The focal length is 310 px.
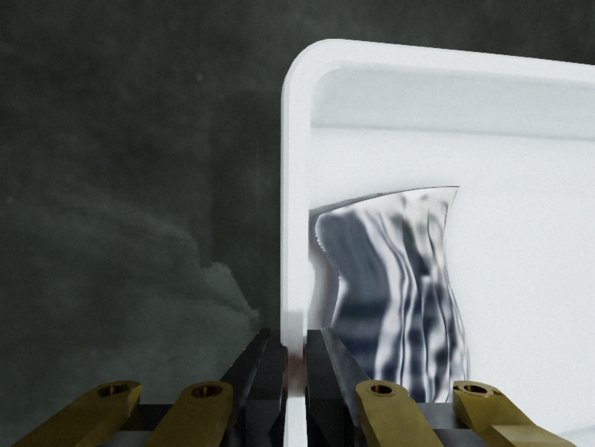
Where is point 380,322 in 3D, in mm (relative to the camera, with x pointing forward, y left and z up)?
(154, -42, -50)

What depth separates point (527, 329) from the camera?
202 mm

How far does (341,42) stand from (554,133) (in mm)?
157

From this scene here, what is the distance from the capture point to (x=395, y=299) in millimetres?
153

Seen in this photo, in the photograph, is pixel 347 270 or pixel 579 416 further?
pixel 579 416

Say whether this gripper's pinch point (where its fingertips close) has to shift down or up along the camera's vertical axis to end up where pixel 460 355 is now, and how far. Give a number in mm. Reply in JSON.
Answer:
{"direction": "down", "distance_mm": 20}

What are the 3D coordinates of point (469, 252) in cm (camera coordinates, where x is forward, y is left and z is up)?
(18.5, -10.4, -1.8)

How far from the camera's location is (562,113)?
0.493 ft

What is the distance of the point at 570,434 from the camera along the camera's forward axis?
220 millimetres

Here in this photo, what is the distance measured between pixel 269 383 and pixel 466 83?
0.409 ft

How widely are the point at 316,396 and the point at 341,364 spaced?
20mm

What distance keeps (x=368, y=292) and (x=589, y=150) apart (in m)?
0.176

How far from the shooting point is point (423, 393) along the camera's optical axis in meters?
0.166

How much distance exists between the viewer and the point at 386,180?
167mm

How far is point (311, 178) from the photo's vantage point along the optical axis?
158 millimetres

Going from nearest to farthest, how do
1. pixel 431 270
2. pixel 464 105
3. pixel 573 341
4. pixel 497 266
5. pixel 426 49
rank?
pixel 426 49 → pixel 464 105 → pixel 431 270 → pixel 497 266 → pixel 573 341

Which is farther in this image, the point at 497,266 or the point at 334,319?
the point at 497,266

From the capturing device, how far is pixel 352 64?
4.01 inches

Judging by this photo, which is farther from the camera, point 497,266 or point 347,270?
point 497,266

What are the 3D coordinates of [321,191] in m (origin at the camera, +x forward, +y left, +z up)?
(0.160, -0.013, 0.017)

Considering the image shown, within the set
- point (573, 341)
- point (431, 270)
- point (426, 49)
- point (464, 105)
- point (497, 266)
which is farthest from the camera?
point (573, 341)

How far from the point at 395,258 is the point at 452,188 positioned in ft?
0.184

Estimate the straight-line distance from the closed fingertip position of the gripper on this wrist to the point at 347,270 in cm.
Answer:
4.5

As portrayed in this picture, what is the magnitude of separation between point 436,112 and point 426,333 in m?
0.115

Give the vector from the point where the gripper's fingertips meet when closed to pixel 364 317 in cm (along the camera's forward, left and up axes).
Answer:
(1.9, -3.4, 1.0)

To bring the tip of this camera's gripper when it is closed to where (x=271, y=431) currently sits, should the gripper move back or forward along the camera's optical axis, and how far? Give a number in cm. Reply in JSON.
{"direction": "back", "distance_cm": 5.3}

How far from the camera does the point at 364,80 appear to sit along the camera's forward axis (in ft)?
0.364
